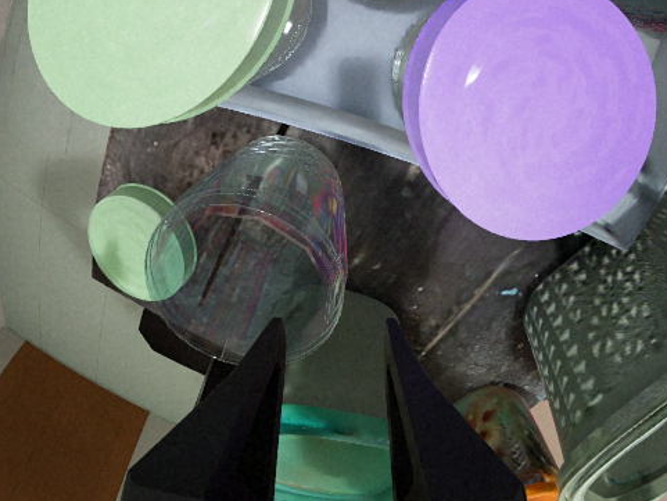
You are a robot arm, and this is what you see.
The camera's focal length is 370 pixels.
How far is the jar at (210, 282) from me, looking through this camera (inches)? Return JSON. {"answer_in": 8.3}
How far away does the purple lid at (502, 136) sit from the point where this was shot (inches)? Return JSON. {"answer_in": 4.1}
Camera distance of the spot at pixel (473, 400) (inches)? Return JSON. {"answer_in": 13.0}
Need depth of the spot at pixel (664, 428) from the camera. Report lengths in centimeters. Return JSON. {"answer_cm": 21.9}
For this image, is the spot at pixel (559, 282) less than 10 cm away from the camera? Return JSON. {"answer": false}
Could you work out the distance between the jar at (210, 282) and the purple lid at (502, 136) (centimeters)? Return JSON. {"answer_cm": 17.3}
